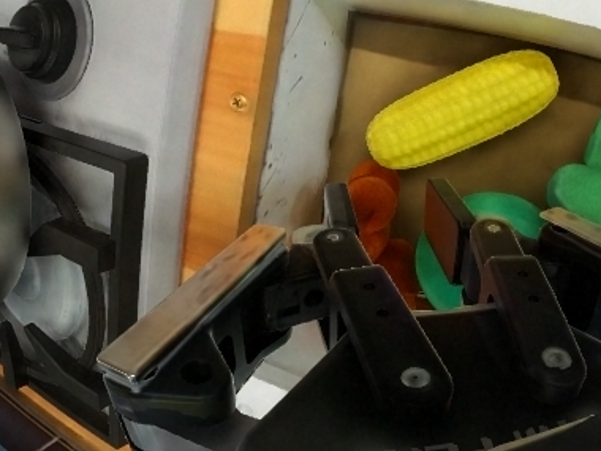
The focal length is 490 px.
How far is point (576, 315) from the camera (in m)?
0.115
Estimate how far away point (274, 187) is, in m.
0.192
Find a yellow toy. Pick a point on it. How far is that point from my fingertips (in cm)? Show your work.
Where the fingertips would meet: at (385, 201), depth ≈ 17.1 cm
Yellow toy: at (402, 135), depth ≈ 20.0 cm
Ahead = object depth - fingertip depth = 20.0 - 17.1 = 2.9 cm
Right of the fingertips ≈ 1.3 cm
Down from the fingertips ≈ -2.6 cm
Total distance = sqrt(ahead^2 + right^2 + down^2) = sqrt(2.9^2 + 1.3^2 + (-2.6)^2) = 4.1 cm
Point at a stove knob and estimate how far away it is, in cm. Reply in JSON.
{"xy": [35, 51], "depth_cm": 16.4}
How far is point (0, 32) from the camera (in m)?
0.162
